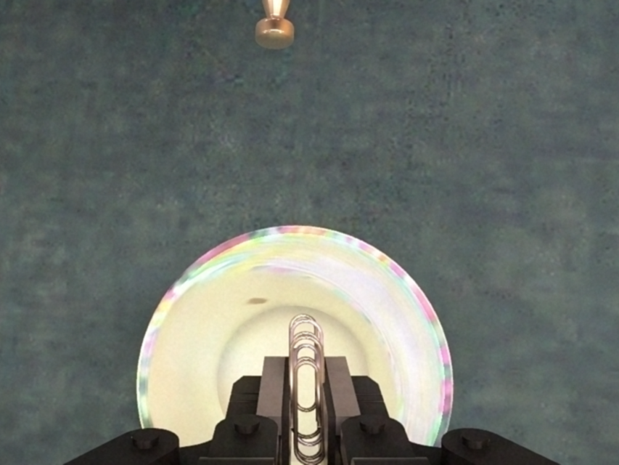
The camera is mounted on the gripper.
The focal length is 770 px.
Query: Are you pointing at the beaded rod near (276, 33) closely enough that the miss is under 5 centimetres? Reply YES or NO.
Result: NO.
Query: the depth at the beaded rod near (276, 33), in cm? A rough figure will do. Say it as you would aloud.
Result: Twenty-two centimetres.
